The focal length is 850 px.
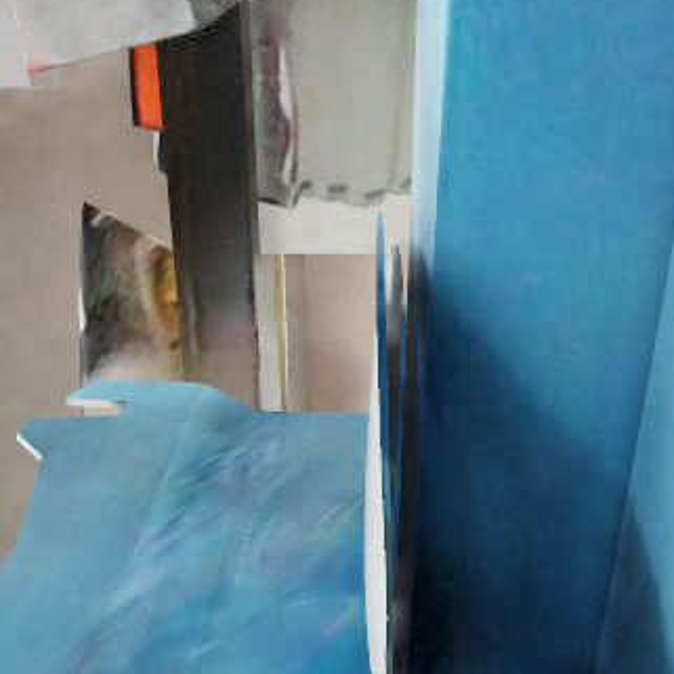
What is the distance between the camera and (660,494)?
8.1 centimetres

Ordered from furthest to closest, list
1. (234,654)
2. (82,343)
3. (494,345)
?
(82,343), (234,654), (494,345)

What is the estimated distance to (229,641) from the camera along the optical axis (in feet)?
0.612

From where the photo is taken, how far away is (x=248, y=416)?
286 millimetres

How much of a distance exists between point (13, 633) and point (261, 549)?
2.48 inches

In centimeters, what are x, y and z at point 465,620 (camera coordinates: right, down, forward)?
(1.8, 4.0, 11.6)

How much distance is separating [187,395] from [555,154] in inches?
8.37

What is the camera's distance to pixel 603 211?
0.277 ft

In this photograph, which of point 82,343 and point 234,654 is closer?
point 234,654

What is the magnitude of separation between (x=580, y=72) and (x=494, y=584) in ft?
0.211

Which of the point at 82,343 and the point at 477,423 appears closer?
the point at 477,423

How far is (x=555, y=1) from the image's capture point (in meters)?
0.084

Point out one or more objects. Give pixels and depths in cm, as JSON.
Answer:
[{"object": "thin white panel", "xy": [370, 540], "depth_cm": 15.4}]

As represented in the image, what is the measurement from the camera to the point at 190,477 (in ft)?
0.787

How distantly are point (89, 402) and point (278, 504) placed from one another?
8.1 cm

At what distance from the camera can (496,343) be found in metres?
0.100

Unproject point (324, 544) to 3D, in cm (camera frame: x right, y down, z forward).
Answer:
(-0.3, 5.5, 22.0)

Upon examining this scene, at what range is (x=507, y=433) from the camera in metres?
0.102
